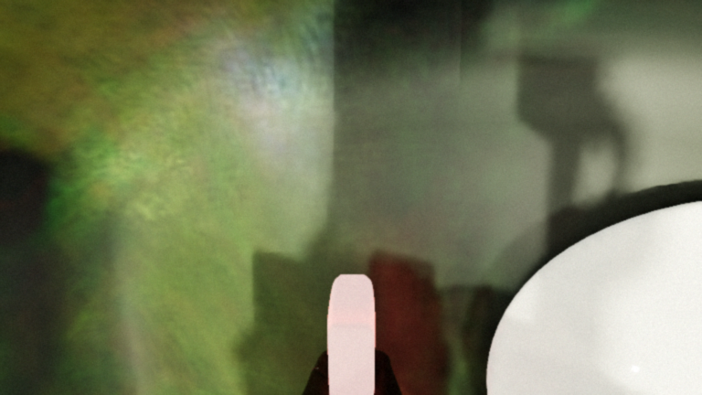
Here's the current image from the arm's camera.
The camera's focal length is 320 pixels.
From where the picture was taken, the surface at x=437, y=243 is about 9.2 cm away.
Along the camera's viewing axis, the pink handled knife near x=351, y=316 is 7.1 cm out.
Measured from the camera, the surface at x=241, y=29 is 8.4 cm away.
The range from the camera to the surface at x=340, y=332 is 6.8 cm.
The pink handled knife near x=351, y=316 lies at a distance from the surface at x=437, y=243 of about 3.5 cm.
